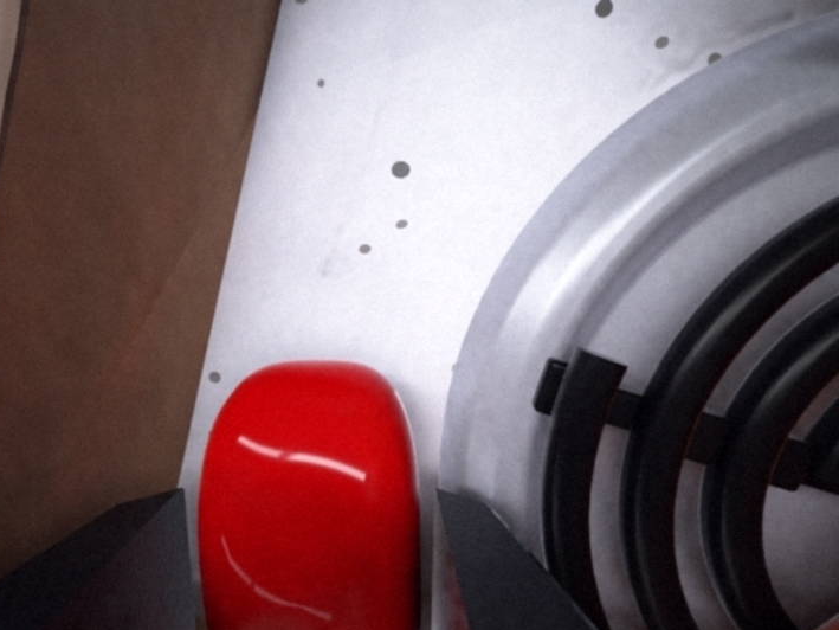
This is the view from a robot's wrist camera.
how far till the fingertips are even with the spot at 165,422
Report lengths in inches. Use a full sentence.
The spot at 165,422 lies ahead of the gripper tips, along the gripper axis, by 0.4 in.
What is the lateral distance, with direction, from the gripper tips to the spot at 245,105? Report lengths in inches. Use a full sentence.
Measured left/right from the fingertips, the spot at 245,105 sits 0.4 in left.
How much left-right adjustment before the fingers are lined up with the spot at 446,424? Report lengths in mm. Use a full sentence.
Laterally, the spot at 446,424 lies away from the gripper tips by 22 mm right.
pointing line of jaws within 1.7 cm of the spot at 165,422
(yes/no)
no
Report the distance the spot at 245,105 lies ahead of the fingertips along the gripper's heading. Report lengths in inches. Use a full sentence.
The gripper's remaining advance to be level with the spot at 245,105 is 0.5 in.
